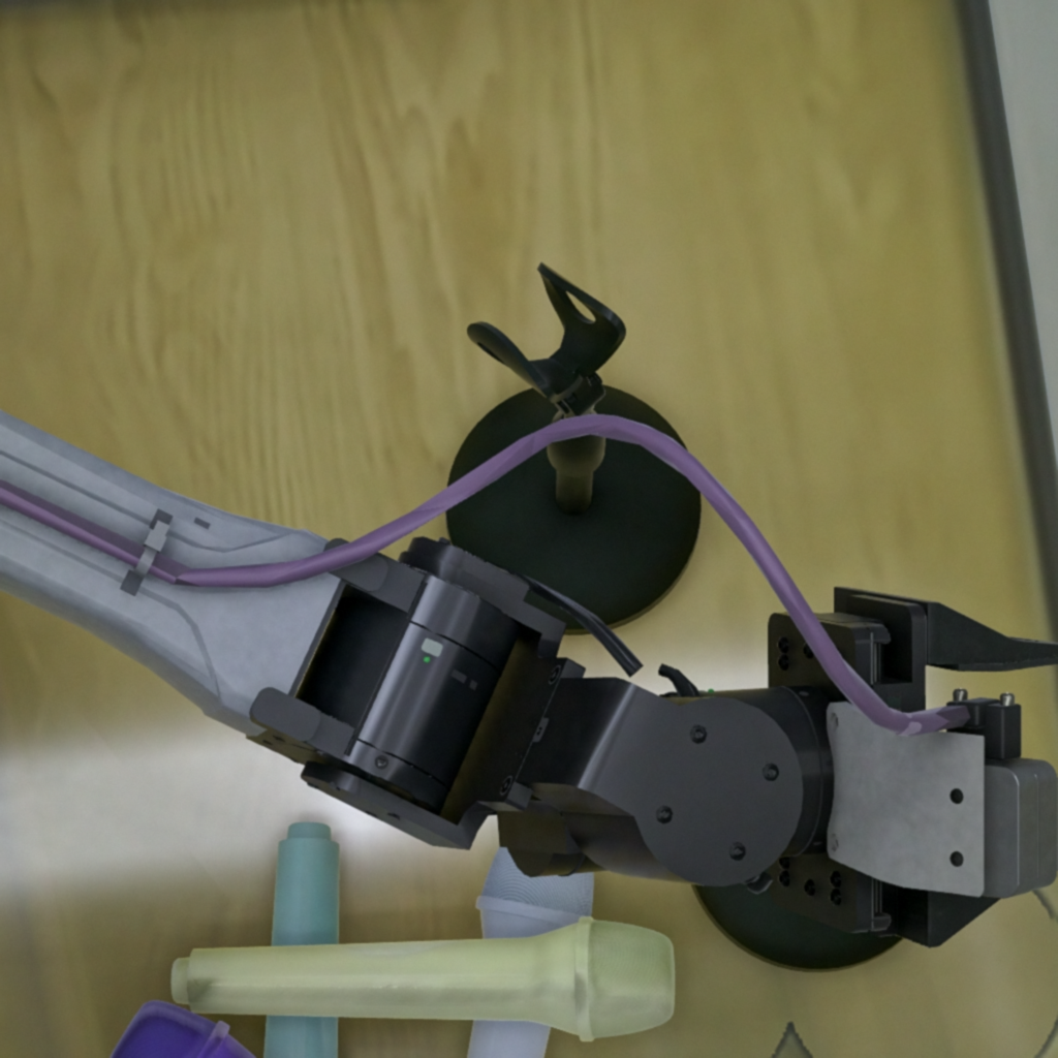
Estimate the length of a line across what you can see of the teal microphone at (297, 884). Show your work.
True size ≈ 2.7 cm
Edge pixels: (275, 884), (338, 884)
Size in the image = 338 - 275 = 63 px
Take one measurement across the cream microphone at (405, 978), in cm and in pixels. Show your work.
True size ≈ 21.4 cm
Edge pixels: (171, 978), (674, 978)
Size in the image = 674 - 171 = 503 px
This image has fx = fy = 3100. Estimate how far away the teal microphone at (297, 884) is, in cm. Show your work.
Distance from the camera = focal length * true size / size in the image = 3100 * 2.7 / 63 = 132.9 cm
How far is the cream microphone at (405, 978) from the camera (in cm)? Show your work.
Distance from the camera = focal length * true size / size in the image = 3100 * 21.4 / 503 = 131.9 cm
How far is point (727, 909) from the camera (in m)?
1.359
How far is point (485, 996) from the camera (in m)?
1.295
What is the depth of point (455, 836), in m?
0.982
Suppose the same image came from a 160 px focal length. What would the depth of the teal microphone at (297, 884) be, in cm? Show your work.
Distance from the camera = focal length * true size / size in the image = 160 * 2.7 / 63 = 6.9 cm
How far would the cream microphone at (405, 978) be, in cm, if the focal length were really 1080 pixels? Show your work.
Distance from the camera = focal length * true size / size in the image = 1080 * 21.4 / 503 = 45.9 cm
